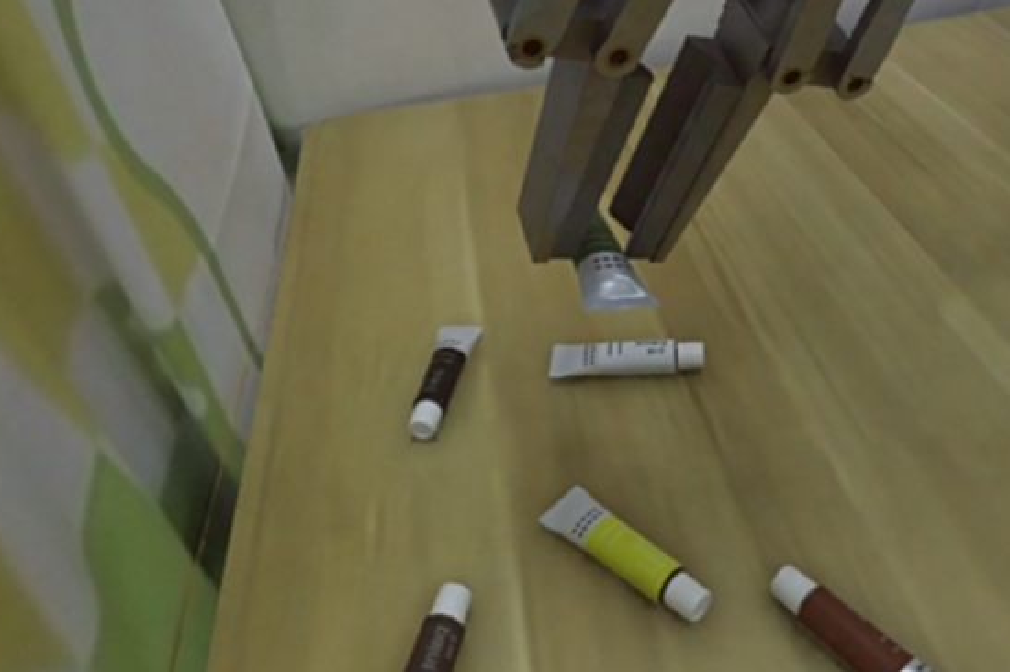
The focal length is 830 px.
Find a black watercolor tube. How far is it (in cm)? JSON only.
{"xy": [452, 355], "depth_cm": 34.9}
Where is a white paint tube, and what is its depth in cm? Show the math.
Position in the image: (647, 351)
Opposite edges: (551, 361), (677, 355)
Apparent size = √((677 − 551)² + (361 − 355)²) = 126 px
True size ≈ 5.4 cm
Depth = focal length × true size ÷ apparent size = 830 × 5.4 ÷ 126 = 35.6 cm
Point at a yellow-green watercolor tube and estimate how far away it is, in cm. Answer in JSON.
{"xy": [634, 562], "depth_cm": 26.2}
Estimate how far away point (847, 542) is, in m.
0.277
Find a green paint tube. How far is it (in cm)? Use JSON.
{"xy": [610, 276], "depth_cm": 21.3}
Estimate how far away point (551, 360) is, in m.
0.350
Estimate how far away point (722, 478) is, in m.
0.302
